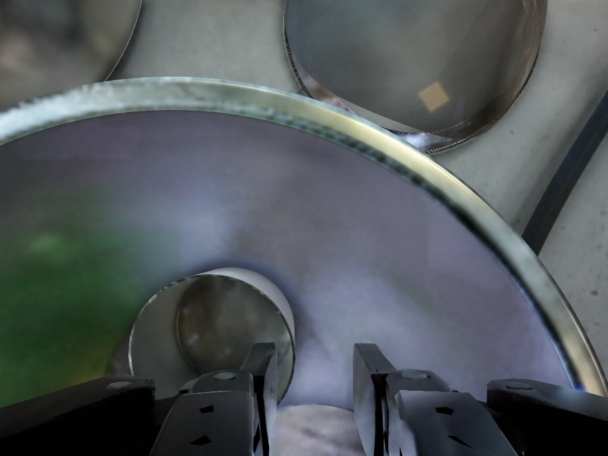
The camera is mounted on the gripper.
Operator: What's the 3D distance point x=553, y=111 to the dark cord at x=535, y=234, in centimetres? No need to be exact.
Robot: 6 centimetres
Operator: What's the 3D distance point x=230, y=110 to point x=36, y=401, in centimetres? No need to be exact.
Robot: 7 centimetres
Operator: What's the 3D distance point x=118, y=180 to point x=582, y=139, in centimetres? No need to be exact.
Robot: 17 centimetres
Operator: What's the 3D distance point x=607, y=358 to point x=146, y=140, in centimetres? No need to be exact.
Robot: 19 centimetres
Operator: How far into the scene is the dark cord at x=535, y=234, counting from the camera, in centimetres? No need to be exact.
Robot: 15 centimetres
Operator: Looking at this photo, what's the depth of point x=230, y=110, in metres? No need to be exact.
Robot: 0.09 metres
